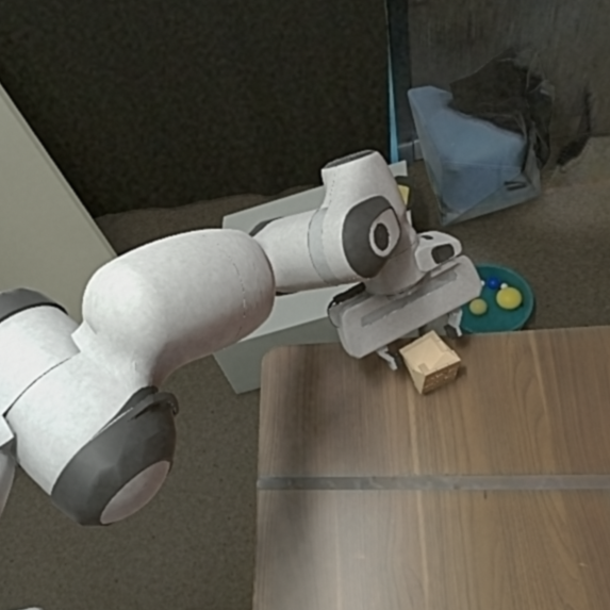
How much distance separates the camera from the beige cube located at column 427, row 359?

Approximately 0.91 m.

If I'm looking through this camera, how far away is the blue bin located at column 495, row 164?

Approximately 1.79 m.

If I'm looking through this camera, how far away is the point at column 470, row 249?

Approximately 2.10 m.

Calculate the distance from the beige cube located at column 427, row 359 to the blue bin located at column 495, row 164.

Approximately 1.04 m.

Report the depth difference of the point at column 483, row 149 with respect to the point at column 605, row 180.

Approximately -0.34 m.

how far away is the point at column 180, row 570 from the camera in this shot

Approximately 1.72 m.

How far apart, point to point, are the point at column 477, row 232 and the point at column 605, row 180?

Approximately 0.43 m.

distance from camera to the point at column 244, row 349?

Approximately 1.76 m.

